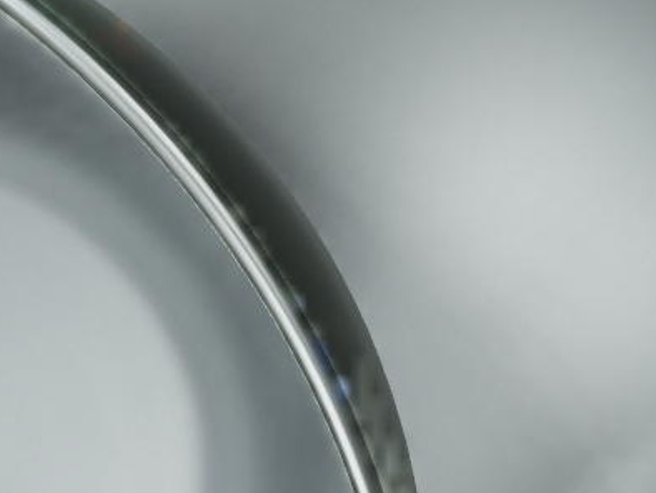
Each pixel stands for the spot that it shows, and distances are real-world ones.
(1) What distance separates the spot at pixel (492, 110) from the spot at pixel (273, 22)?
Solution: ~0.032 m
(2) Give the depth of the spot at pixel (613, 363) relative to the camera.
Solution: ~0.168 m
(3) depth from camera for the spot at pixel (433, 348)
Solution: ~0.174 m
